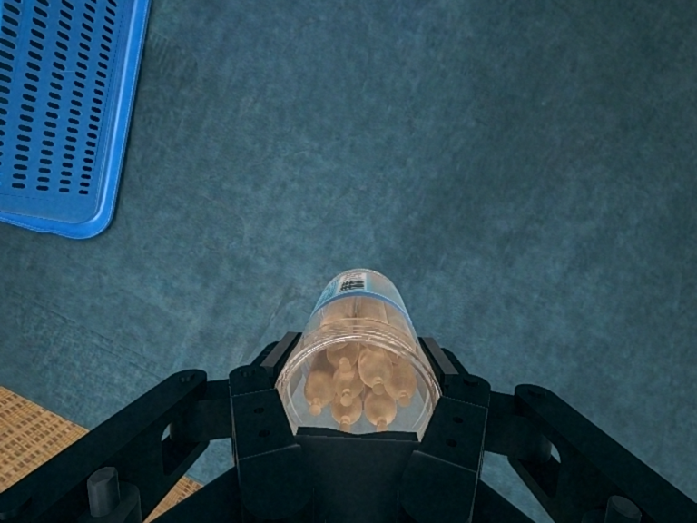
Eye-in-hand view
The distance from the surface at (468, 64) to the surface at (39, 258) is 47.1 cm.
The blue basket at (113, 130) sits 31.9 cm from the camera.
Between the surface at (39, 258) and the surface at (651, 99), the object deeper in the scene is the surface at (39, 258).
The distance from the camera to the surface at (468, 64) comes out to 29.8 cm.
